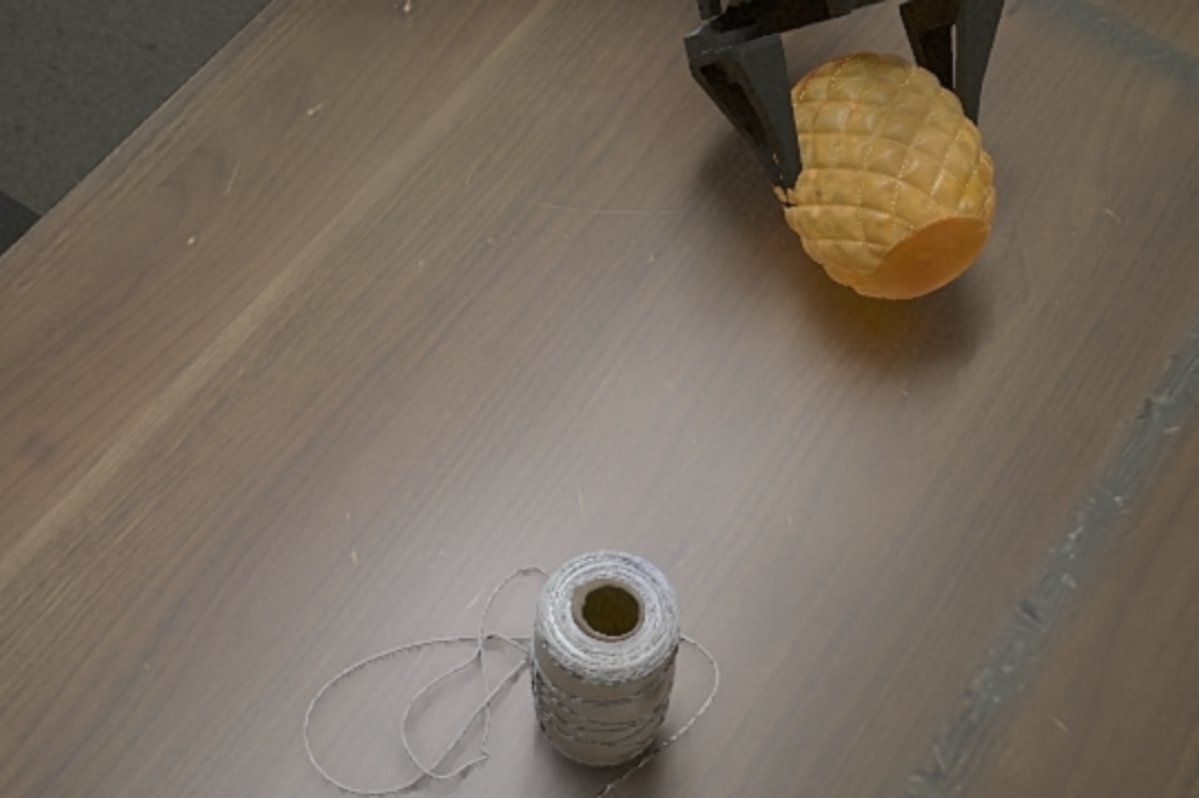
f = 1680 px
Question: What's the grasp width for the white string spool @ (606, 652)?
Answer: ~5.3 centimeters

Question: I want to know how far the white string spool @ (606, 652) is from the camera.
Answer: ~56.9 centimeters

